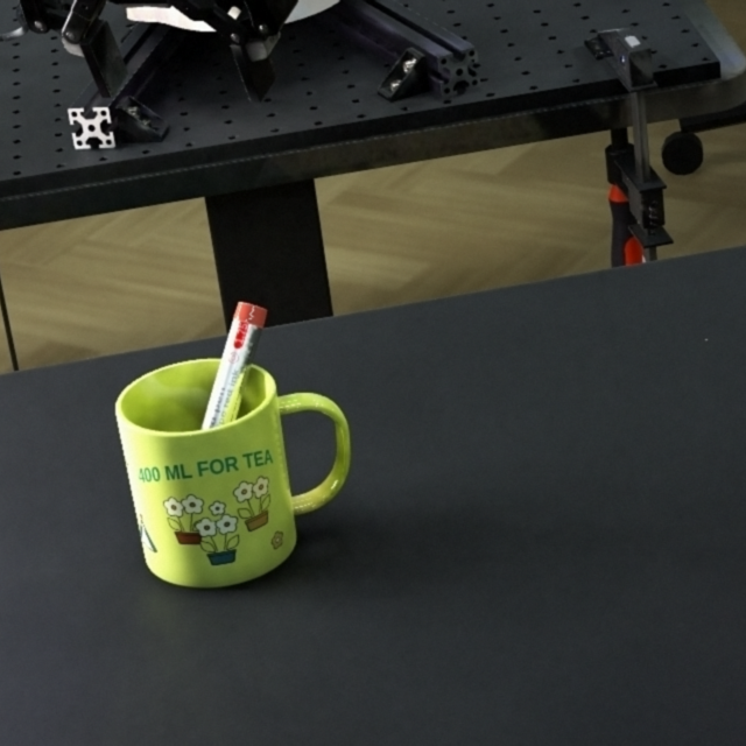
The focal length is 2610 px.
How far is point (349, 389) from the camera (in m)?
1.569
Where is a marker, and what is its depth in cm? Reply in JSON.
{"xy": [232, 380], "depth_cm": 139.3}
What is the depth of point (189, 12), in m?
1.310
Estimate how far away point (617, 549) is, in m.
1.365
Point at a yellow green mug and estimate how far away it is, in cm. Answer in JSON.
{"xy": [215, 498], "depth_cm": 136.4}
